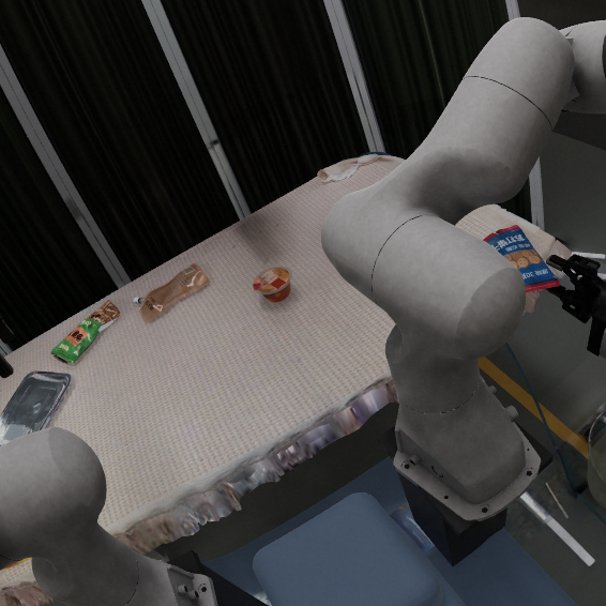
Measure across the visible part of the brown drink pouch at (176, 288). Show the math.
Actual size ≈ 18.5 cm
Endpoints: (140, 313), (203, 271)
Size in pixels = sqrt((203 - 140)^2 + (313 - 271)^2) = 76 px
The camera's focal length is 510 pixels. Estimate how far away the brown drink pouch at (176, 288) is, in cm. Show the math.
Depth = focal length * actual size / size in pixels = 510 * 18.5 / 76 = 124.1 cm
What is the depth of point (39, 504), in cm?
36.3
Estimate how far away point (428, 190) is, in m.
0.487
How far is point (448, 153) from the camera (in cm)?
45.7
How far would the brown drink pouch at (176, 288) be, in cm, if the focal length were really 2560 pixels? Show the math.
Depth = focal length * actual size / size in pixels = 2560 * 18.5 / 76 = 623.2 cm
